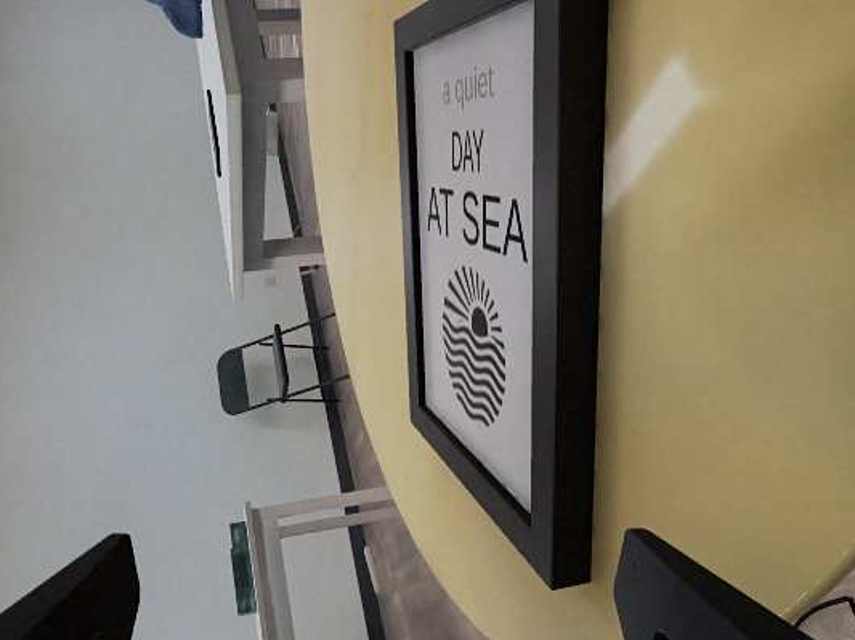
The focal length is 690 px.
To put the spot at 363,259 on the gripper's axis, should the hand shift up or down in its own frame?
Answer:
down
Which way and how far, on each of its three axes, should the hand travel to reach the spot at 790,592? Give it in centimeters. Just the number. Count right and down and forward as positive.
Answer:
[9.3, 3.7, 3.0]
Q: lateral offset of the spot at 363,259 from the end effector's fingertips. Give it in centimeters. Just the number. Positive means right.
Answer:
-0.2
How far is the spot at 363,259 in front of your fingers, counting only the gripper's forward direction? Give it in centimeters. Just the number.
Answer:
39.3
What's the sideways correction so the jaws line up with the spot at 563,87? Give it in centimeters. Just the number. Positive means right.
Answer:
5.3
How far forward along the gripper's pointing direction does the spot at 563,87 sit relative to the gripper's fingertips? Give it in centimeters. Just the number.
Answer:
11.9
